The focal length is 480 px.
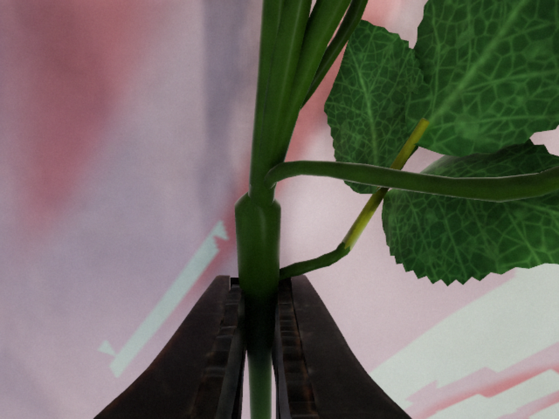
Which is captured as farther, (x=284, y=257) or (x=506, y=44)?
(x=284, y=257)

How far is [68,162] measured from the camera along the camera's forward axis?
95 millimetres

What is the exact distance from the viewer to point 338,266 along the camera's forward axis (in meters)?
0.12

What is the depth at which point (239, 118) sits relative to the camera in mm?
91

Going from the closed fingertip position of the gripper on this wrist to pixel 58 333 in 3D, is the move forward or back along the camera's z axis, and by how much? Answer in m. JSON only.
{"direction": "forward", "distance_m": 0.031}

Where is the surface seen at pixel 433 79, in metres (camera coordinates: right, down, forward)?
(0.024, -0.020, 0.073)

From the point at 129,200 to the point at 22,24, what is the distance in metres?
0.04

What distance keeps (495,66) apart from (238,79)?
0.04 metres

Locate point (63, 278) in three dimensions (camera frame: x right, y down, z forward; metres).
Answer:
(-0.051, 0.016, 0.114)

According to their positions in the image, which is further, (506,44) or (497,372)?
(497,372)

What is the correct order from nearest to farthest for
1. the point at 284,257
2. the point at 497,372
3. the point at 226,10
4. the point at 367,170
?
the point at 367,170 → the point at 226,10 → the point at 284,257 → the point at 497,372

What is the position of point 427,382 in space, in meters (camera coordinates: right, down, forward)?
(0.046, 0.053, 0.148)

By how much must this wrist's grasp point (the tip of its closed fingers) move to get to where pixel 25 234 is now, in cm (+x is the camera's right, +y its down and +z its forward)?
(-5.2, -1.3, 1.0)

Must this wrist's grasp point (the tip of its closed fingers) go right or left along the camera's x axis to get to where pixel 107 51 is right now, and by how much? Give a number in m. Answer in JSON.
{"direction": "left", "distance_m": 0.026}

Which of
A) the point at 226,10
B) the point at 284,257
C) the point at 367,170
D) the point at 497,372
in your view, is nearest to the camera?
the point at 367,170

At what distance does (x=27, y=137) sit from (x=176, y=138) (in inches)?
1.11

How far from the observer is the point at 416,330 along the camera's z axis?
132mm

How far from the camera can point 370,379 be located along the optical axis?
0.192ft

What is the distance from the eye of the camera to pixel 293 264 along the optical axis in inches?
3.37

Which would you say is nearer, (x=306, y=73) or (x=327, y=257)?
(x=306, y=73)

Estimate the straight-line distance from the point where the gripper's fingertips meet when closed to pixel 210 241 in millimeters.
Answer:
21

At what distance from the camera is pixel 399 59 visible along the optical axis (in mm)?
79

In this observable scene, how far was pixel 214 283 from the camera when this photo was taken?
0.09 m

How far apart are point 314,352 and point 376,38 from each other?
0.05 m

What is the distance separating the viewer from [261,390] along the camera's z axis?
0.10m

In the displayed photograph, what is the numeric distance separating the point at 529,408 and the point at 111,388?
5.03 inches
